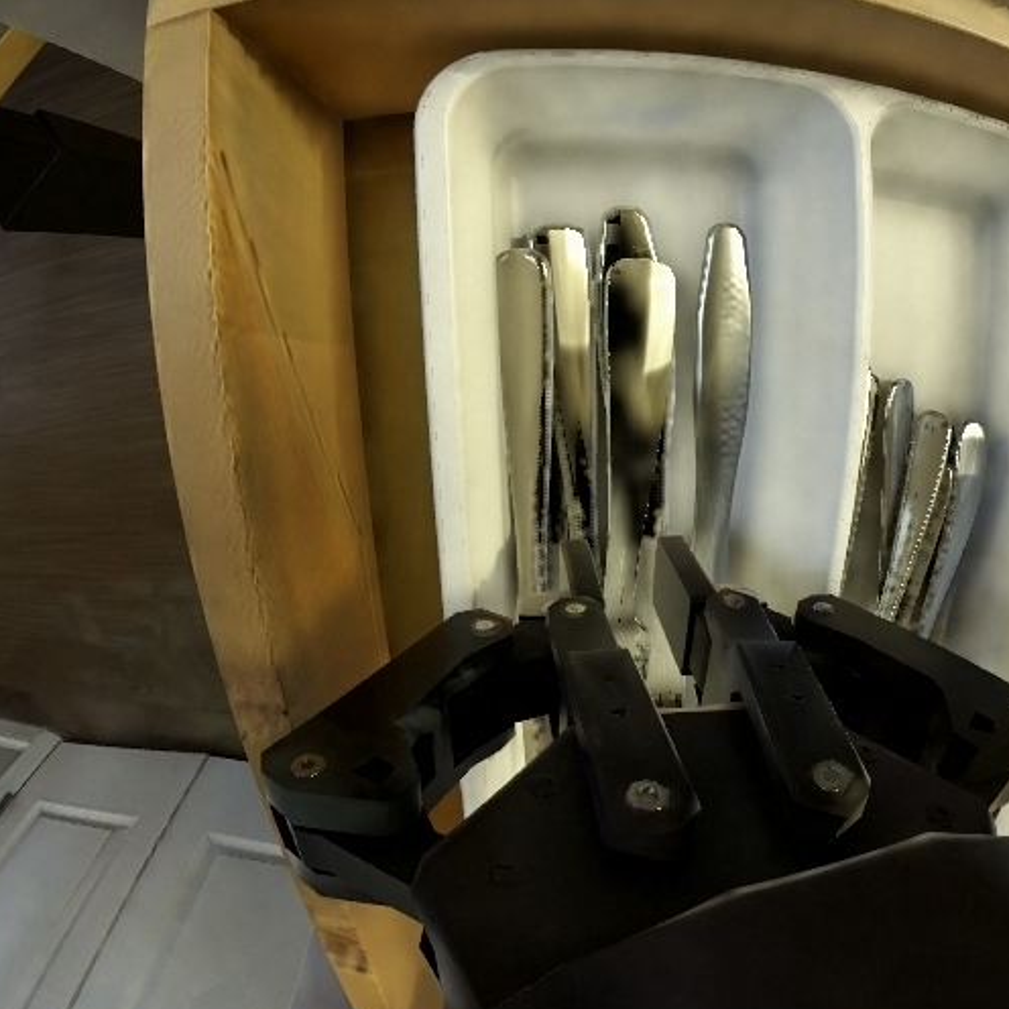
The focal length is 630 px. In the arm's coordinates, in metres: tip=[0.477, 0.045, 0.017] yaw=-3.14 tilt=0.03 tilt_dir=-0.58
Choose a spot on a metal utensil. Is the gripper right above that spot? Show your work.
Metal utensil: pixel (892, 503)
Where the gripper would land: (613, 546)
Error right in the image ~ 0.094 m
Error up in the image ~ 0.014 m
Image right, in the arm's axes = (cos(yaw), sin(yaw)) = (cos(-3.14), sin(-3.14)) = (-1.000, -0.002)
Image up, in the arm's axes = (-sin(yaw), cos(yaw)) = (0.002, -1.000)
Move = error right * image right + error up * image up = 0.094 * (-1.000, -0.002) + 0.014 * (0.002, -1.000) = (-0.094, -0.014) m
Goal = tip + move = (0.477, 0.045) + (-0.094, -0.014) = (0.383, 0.031) m
Length of the move = sqrt((-0.094)**2 + (-0.014)**2) = 0.095 m
Lined up (within 0.02 m)? 0.095 >= 0.02, so no
